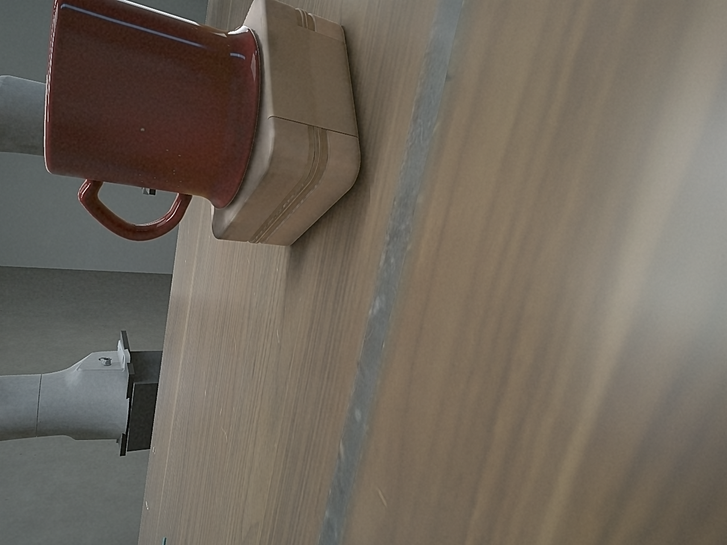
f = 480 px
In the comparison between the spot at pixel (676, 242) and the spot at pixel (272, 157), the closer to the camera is the spot at pixel (676, 242).
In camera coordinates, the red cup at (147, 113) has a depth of 20.1 centimetres.
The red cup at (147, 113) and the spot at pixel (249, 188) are 5.2 centimetres apart.
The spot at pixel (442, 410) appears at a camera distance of 17.1 centimetres.
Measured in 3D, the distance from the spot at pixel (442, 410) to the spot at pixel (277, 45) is 17.6 centimetres.
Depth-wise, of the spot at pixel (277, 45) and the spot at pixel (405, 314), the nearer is the spot at pixel (405, 314).
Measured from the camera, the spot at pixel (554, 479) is 13.1 centimetres away.
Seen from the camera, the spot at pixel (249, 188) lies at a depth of 22.7 centimetres.
